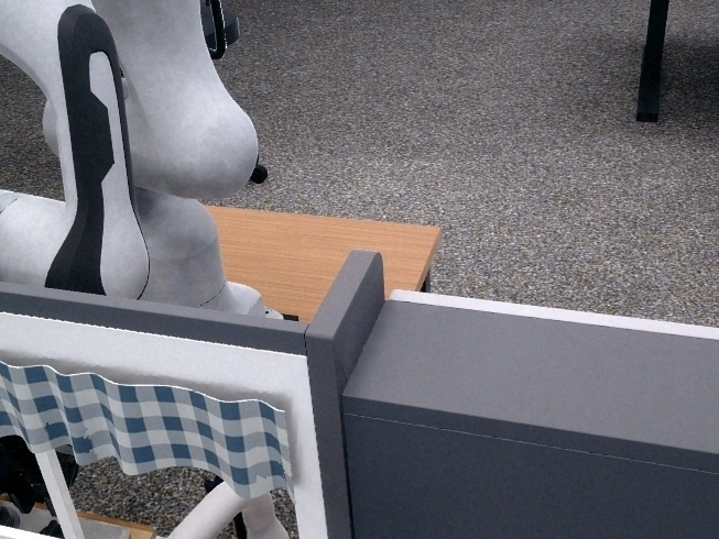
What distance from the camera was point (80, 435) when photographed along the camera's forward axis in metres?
0.406

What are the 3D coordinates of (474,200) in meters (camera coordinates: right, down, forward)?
(0.334, -0.201, 2.578)

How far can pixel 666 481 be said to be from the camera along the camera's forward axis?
0.337 meters

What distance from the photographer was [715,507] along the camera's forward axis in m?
0.337

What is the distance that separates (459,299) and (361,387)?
75mm

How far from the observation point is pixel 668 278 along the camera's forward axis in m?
2.190

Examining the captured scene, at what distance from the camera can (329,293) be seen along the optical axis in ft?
1.205

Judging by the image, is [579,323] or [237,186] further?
[237,186]

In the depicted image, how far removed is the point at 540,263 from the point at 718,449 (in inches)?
78.21

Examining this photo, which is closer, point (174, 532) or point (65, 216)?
point (174, 532)

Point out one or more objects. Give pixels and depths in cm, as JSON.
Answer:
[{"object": "tap spout", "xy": [208, 523], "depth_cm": 63.0}]

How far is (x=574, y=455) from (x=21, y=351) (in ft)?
0.809

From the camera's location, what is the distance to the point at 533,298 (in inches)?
84.78

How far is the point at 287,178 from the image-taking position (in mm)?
2765

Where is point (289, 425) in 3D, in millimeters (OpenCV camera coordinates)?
(-30, 66, 377)

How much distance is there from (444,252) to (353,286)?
1996 mm

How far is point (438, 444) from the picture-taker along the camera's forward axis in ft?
1.186

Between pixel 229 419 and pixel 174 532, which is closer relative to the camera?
pixel 229 419
